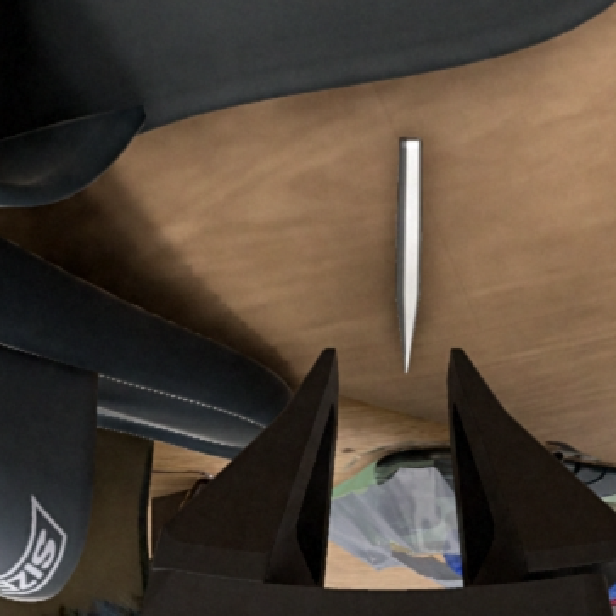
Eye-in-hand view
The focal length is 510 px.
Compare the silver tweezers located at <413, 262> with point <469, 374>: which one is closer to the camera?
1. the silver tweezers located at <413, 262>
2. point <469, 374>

2

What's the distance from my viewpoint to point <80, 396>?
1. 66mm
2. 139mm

2

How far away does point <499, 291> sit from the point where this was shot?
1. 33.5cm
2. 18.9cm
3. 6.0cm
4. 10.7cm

2

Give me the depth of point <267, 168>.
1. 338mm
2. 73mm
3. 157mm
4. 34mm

3

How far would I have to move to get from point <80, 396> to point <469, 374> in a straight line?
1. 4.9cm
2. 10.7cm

2

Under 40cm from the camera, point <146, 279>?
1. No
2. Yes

2

